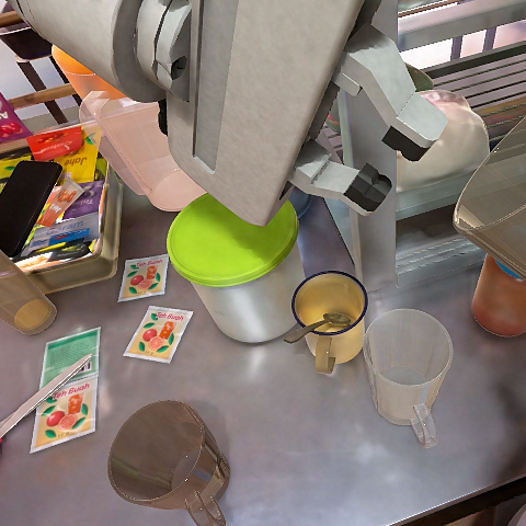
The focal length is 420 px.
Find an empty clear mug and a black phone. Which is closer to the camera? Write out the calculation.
Empty clear mug: at (414, 349), depth ≈ 43.7 cm
Black phone: at (31, 176), depth ≈ 65.3 cm
Comparison: 43.7 < 65.3
Closer: empty clear mug
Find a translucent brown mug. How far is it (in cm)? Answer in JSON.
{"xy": [178, 459], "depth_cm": 43.1}
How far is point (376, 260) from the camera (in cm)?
49.9
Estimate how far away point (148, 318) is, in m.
0.564
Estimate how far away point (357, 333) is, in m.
0.458
